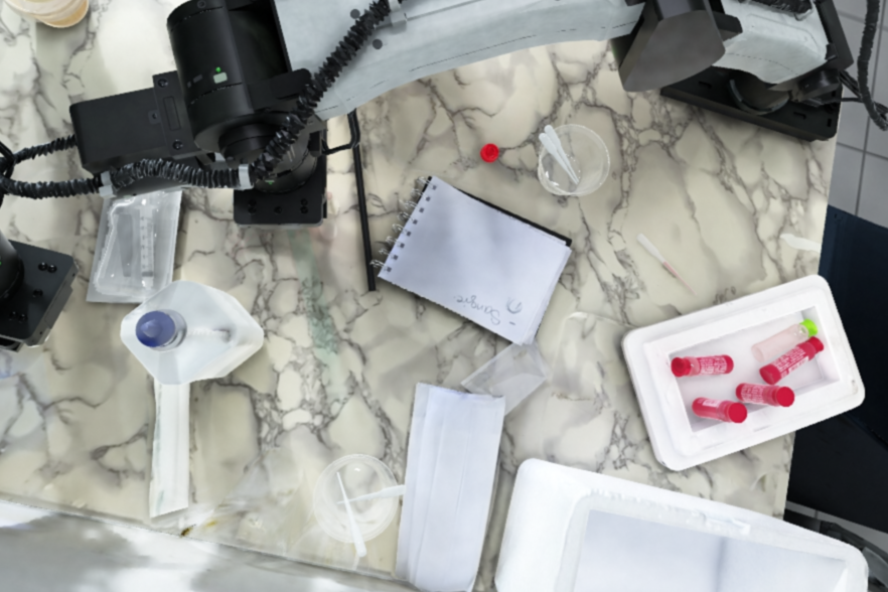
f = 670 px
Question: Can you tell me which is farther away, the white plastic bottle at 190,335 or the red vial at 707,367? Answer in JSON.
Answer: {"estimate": "red vial"}

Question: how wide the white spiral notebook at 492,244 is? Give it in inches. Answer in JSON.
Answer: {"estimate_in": 6.1}

